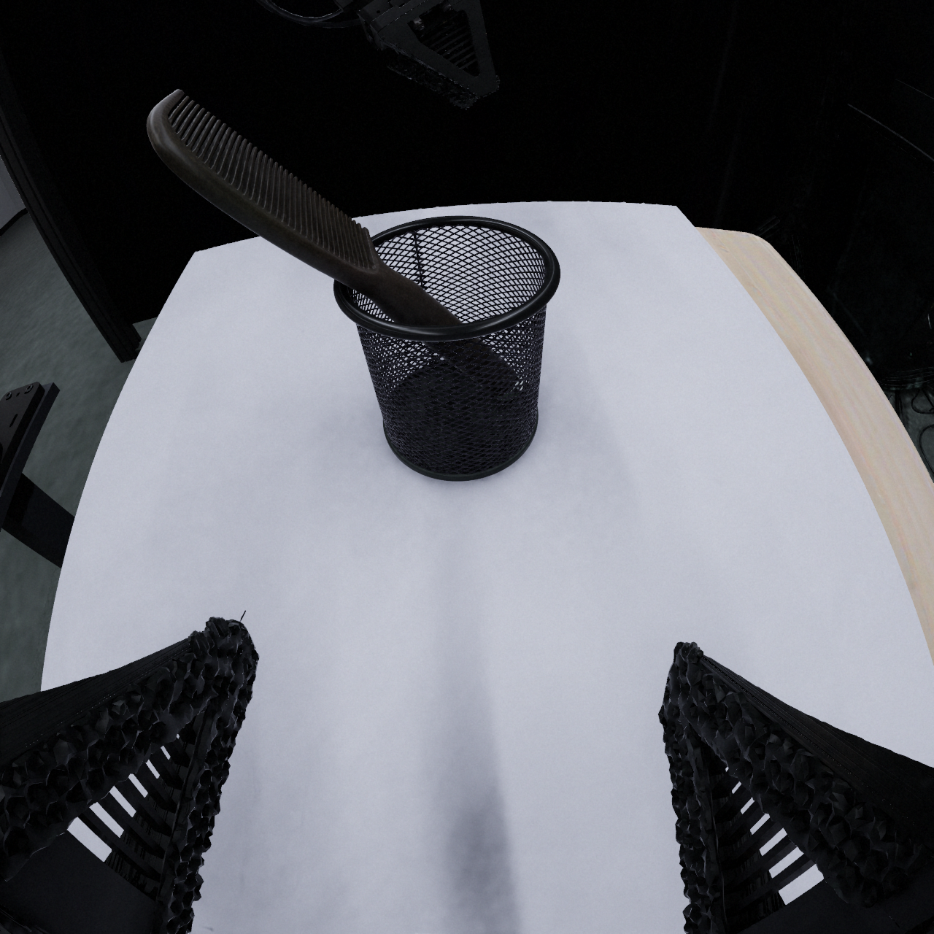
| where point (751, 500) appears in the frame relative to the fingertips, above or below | above |
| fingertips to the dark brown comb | left 3 inches; up 4 inches; forward 3 inches |
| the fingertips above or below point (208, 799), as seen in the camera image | above |
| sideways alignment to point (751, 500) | right 6 inches |
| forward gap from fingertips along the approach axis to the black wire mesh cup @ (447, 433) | 7 inches |
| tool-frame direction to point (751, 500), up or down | down |
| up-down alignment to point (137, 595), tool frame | down 3 inches |
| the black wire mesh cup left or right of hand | left |
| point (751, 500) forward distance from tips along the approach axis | 5 inches |
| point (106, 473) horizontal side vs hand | left |
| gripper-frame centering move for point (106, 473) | left 9 inches; down 1 inch |
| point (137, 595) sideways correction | left 7 inches |
